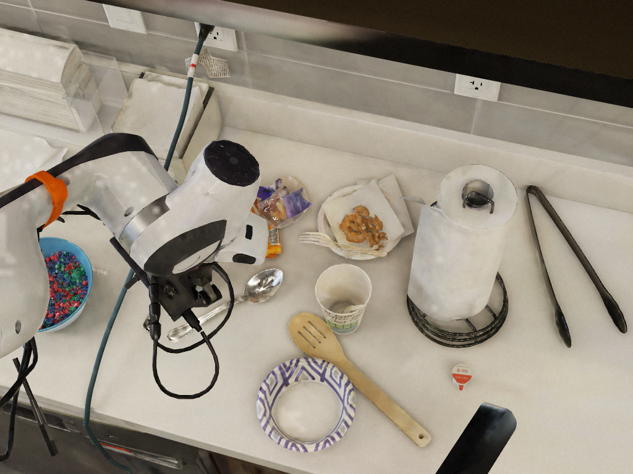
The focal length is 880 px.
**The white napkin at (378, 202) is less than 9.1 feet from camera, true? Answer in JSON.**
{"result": true}

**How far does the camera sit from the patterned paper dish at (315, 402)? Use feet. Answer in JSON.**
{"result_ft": 4.6}

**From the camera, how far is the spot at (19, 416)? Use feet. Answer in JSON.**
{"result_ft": 5.0}

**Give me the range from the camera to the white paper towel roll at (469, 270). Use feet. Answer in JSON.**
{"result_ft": 4.2}

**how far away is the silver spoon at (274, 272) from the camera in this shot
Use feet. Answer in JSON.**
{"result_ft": 4.9}

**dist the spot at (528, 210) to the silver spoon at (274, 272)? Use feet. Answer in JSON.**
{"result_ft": 1.5}

